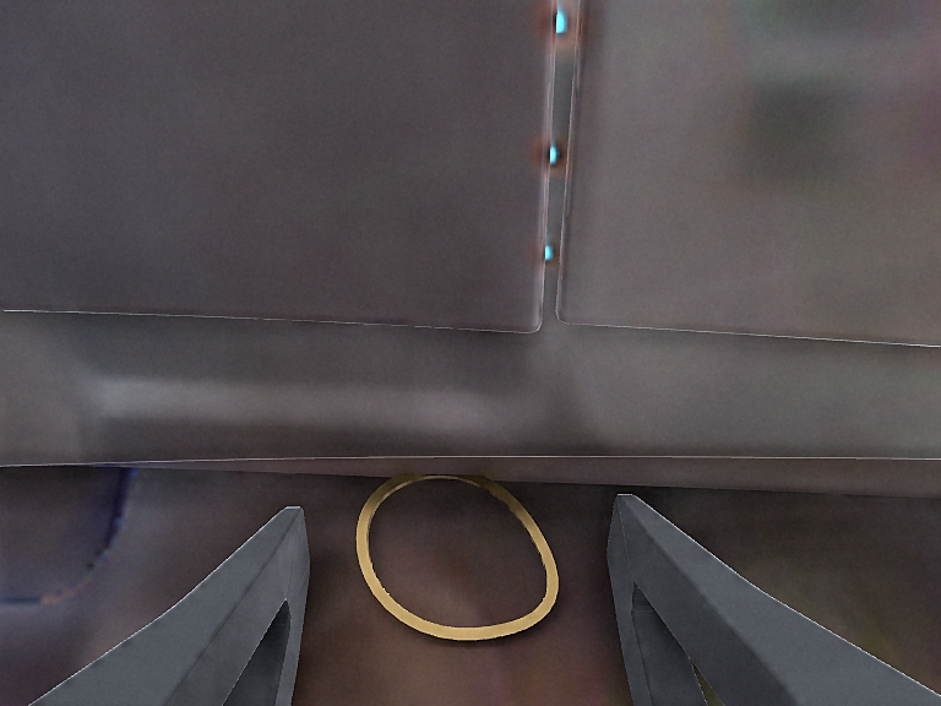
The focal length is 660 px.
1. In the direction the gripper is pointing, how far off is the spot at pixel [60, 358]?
5 mm.
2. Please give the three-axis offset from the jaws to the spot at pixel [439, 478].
Left: 3 mm; up: 2 mm; forward: 11 mm.
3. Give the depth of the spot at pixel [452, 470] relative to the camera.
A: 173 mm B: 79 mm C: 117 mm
C
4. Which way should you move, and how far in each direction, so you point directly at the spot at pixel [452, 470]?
Left: 1 mm; up: 6 mm.
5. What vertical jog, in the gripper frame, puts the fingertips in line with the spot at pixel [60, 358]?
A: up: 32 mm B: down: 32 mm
A
